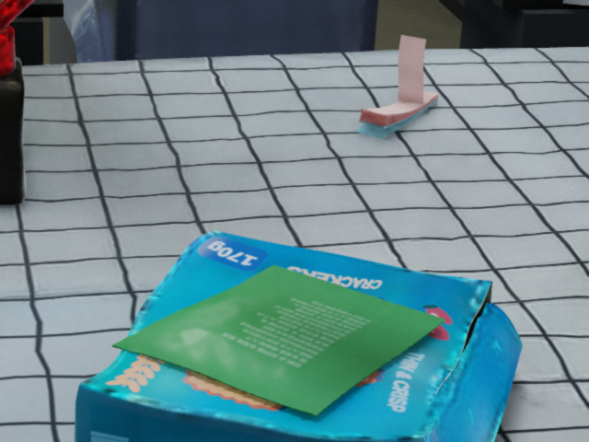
Does the flat green packet near (270,350) lie beyond 50 cm of the camera? Reply YES or NO. YES
Where along the depth axis is the pink strip near (407,57), counting from the camera in centimetres? Answer in a sentence. Measured from the camera, the pink strip near (407,57) is 107.5 cm away.
Which of point (306,42) and the paper strips near (395,115) is at the greater distance from the camera? Answer in a sentence. Of the two, point (306,42) and the paper strips near (395,115), the farther is point (306,42).
What distance separates point (175,336) from the camera in centimetres? Answer in a sentence. From the viewpoint of this photo, point (175,336) is 69.5 cm away.
What's the camera's distance to point (367,190) in centimetres? Answer in a sentence. The camera's distance to point (367,190) comes out to 97.0 cm.
